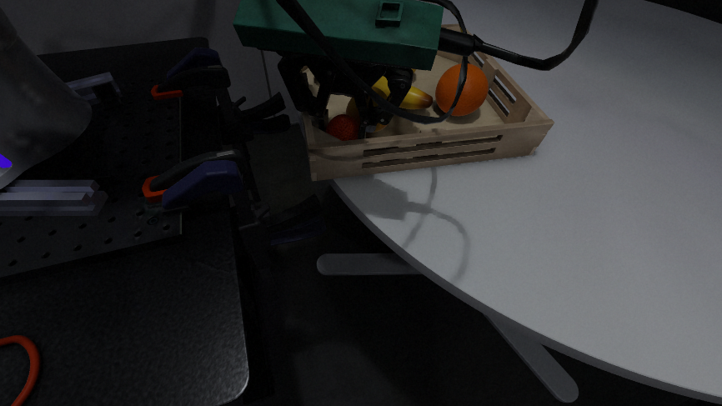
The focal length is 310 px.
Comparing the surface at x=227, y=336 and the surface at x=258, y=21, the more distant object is the surface at x=227, y=336.
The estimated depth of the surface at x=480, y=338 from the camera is 99.8 centimetres.
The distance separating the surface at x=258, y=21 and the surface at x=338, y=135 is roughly 17.7 centimetres.
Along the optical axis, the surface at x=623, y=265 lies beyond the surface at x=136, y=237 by 5.6 centimetres.
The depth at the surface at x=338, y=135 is 36.5 centimetres.
